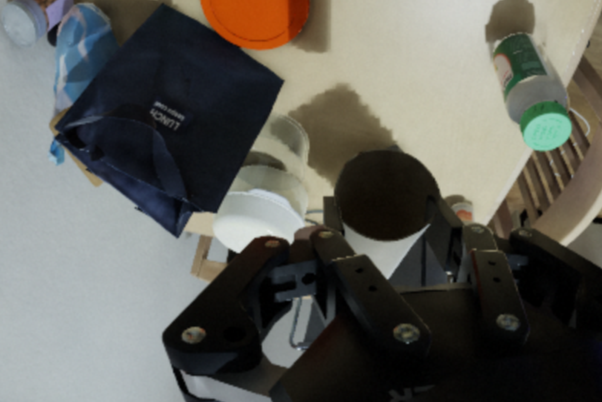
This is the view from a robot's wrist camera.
To line the gripper up with the plastic bottle near column 523, row 60 in its own frame, it must move 3.3 inches up.
The distance separating the navy bag near column 149, row 141 from the fingertips is 13.2 inches.
In the gripper's forward direction, the gap from the tips to the plastic bottle near column 523, row 60 measures 9.2 inches.
The plastic bottle near column 523, row 60 is positioned to the gripper's right.
